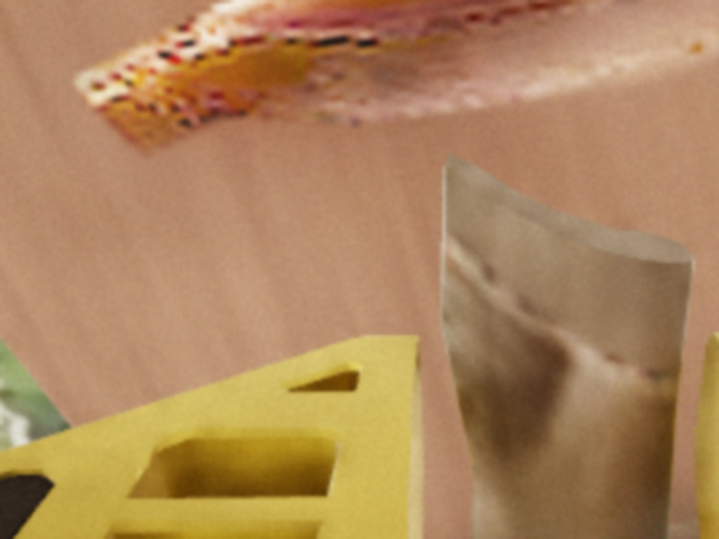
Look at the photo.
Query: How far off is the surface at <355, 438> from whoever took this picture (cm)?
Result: 7.9cm
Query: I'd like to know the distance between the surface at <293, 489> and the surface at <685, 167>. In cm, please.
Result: 9.7cm
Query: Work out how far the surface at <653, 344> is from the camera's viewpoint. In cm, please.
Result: 9.6cm
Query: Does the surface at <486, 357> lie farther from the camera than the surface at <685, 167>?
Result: no
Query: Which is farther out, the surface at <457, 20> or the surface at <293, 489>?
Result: the surface at <457, 20>
